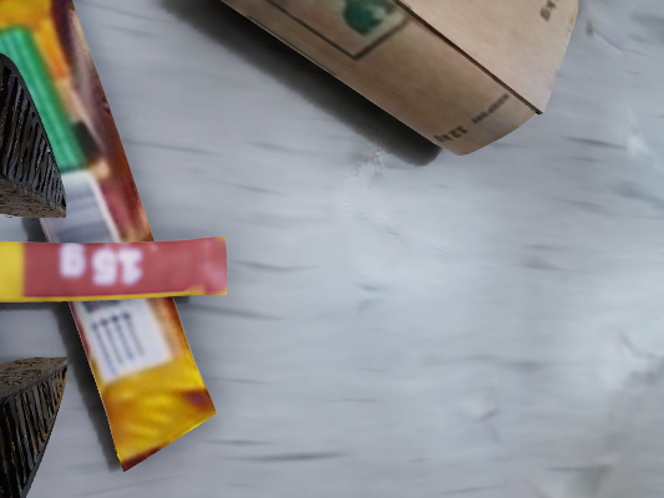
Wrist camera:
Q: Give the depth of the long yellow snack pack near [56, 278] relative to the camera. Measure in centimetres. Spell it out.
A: twenty-two centimetres
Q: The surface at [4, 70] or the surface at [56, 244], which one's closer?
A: the surface at [4, 70]
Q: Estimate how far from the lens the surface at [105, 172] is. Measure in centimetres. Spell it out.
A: twenty-three centimetres
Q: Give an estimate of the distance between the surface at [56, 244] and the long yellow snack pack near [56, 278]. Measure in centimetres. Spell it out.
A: one centimetre
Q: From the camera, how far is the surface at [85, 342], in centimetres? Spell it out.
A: twenty-three centimetres
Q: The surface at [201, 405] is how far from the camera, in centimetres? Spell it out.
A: twenty-five centimetres
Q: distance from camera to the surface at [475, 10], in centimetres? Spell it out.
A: twenty-four centimetres
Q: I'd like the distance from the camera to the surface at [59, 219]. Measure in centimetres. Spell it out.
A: twenty-three centimetres
